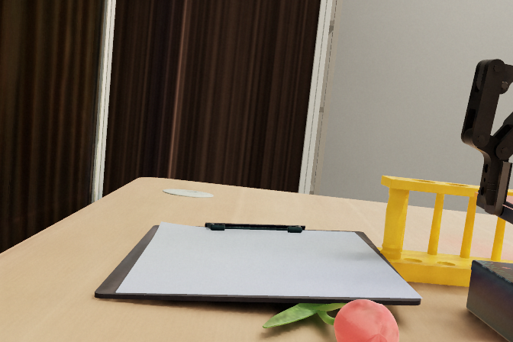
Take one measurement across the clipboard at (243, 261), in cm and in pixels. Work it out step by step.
Actual size ≈ 22.0 cm
Edge pixels: (122, 259), (392, 265)
Size in pixels = sqrt((392 - 122)^2 + (265 - 259)^2) = 270 px
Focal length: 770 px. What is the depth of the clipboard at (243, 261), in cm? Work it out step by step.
Distance from the camera = focal length * actual size / size in pixels = 770 * 22.0 / 270 = 62.7 cm
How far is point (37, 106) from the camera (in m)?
1.183
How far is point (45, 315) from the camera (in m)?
0.461
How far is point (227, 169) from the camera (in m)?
2.097
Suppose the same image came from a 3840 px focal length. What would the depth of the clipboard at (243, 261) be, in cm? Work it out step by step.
Distance from the camera = focal length * actual size / size in pixels = 3840 * 22.0 / 270 = 312.9 cm
